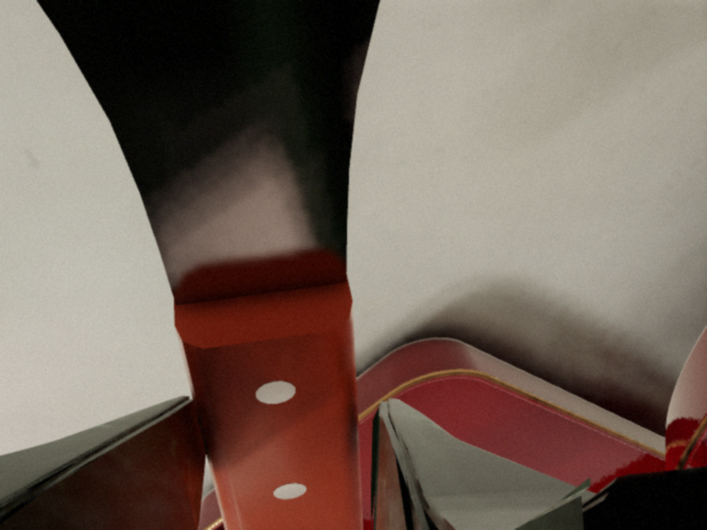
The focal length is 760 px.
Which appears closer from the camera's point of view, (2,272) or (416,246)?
(2,272)

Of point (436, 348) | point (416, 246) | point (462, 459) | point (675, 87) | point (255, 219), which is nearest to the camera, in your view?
point (462, 459)

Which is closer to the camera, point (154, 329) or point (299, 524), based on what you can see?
point (299, 524)

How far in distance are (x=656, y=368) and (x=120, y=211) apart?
0.24m

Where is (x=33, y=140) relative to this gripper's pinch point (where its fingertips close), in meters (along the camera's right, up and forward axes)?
(-0.069, 0.049, 0.081)

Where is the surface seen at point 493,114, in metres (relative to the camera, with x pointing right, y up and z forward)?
(0.039, 0.042, 0.209)

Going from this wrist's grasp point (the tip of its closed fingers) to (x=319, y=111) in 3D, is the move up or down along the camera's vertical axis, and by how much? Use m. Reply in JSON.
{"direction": "up", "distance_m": 0.033}

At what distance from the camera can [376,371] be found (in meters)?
0.28

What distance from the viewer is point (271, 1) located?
66 mm

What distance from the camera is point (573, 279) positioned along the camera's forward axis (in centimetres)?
27.1

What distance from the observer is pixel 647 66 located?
20.7cm

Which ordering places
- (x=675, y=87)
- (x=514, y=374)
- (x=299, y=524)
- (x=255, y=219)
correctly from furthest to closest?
(x=514, y=374) > (x=675, y=87) > (x=299, y=524) > (x=255, y=219)

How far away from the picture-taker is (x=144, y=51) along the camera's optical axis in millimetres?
67

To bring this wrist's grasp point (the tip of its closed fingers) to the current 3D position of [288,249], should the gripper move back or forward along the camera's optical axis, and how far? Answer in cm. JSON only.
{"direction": "back", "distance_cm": 1.9}

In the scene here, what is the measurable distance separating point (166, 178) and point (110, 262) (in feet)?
0.51

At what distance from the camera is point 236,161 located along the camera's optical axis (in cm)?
7.8

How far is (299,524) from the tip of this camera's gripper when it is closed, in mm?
33

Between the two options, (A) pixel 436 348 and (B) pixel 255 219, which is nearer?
(B) pixel 255 219

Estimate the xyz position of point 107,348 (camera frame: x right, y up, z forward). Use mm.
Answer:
(-82, -28, 252)

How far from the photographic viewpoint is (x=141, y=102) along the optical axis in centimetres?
7.1

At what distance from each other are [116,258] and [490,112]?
115 millimetres

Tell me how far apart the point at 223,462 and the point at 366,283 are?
0.481ft

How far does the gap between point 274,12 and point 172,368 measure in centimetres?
21.6

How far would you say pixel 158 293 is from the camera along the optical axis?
0.24 metres

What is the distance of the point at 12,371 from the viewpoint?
252 millimetres

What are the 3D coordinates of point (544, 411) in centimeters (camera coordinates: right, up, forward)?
(8.4, -6.4, 33.2)

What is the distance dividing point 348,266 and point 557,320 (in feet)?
0.30
